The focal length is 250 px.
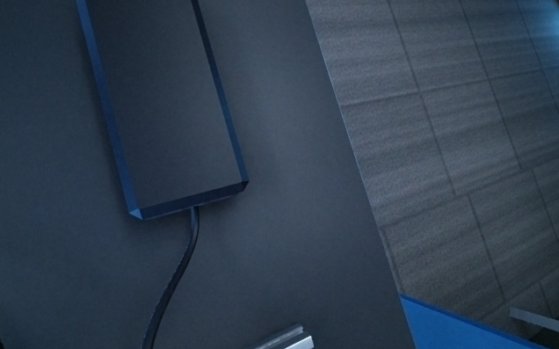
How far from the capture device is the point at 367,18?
1141 mm

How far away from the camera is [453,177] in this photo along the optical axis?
114.7cm

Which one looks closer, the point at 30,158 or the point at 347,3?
the point at 30,158

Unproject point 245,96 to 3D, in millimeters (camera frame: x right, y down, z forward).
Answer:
(-25, -57, 185)

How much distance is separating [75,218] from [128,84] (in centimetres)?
8.1

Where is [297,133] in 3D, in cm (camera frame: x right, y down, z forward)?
(1.4, -3.1, 19.3)

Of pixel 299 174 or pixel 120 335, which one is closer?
pixel 120 335

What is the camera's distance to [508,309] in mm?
1122

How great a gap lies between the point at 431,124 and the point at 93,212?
4.303ft

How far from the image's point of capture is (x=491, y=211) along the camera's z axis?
118.7 cm

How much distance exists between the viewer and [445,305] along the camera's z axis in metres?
1.021

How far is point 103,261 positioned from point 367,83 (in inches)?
44.89

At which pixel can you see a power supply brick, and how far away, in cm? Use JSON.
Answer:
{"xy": [171, 68], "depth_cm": 13.6}

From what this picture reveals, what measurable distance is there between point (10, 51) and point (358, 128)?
100.8cm

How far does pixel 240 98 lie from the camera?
18.3 cm

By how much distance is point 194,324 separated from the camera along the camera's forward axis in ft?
0.496

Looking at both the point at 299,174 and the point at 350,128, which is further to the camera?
the point at 350,128

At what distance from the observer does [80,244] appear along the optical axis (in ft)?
0.460
